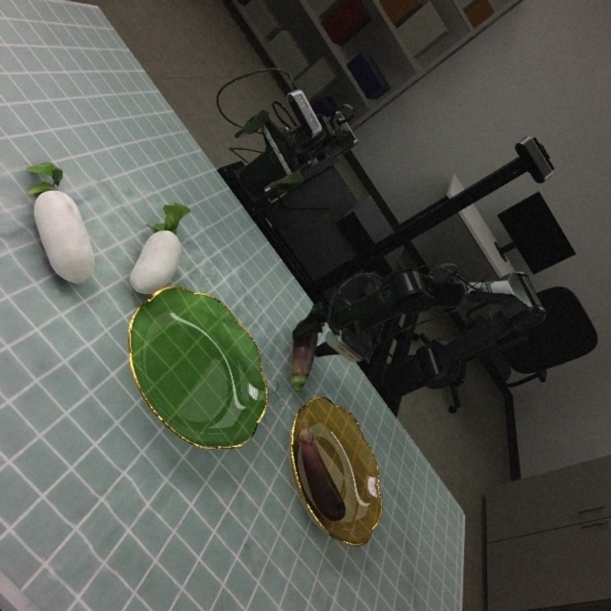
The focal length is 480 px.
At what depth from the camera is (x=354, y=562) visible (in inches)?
31.42

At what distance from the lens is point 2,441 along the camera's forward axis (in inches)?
18.67

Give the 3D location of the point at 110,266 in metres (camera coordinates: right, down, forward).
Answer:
(-0.277, -0.055, 0.681)

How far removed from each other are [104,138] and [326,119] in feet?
1.499

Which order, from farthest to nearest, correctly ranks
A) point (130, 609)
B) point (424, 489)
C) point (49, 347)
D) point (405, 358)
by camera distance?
point (405, 358) → point (424, 489) → point (49, 347) → point (130, 609)

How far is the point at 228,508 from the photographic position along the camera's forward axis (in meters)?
0.650

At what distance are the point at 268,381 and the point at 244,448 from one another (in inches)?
5.71

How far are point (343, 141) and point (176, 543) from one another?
985mm

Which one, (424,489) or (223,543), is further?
(424,489)

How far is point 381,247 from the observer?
1.102 meters

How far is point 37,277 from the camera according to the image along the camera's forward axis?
1.920ft

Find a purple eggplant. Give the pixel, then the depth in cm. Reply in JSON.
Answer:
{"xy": [303, 353], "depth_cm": 90.1}

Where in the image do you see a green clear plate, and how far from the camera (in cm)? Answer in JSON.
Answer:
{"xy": [205, 408], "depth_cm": 69.3}

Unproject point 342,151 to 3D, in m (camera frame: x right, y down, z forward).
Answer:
(0.095, -0.399, 1.243)

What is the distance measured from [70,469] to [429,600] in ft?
2.428

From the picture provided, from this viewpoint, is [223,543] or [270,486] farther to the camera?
[270,486]

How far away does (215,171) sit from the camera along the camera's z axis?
1.021 m

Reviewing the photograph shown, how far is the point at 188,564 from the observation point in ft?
1.862

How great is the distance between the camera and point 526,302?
882mm

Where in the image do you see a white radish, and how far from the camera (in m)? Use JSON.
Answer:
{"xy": [78, 260], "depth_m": 0.589}
